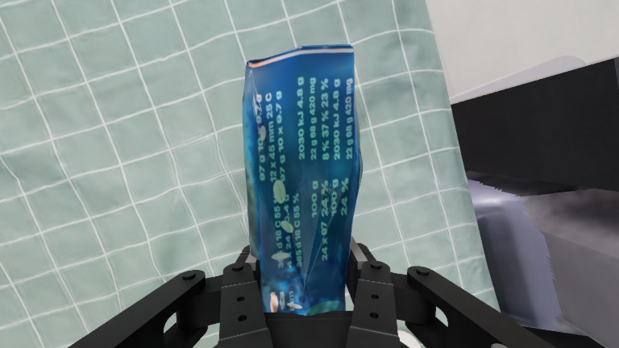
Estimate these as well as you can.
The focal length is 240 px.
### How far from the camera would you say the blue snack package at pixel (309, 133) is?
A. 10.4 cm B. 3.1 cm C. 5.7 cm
A. 10.4 cm

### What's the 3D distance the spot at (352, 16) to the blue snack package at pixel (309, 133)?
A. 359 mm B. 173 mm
B. 173 mm

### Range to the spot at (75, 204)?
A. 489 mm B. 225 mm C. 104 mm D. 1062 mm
B. 225 mm

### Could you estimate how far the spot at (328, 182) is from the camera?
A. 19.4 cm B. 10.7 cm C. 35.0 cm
B. 10.7 cm

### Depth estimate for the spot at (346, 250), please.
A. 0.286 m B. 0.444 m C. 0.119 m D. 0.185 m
C. 0.119 m

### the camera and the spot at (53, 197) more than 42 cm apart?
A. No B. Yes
A. No

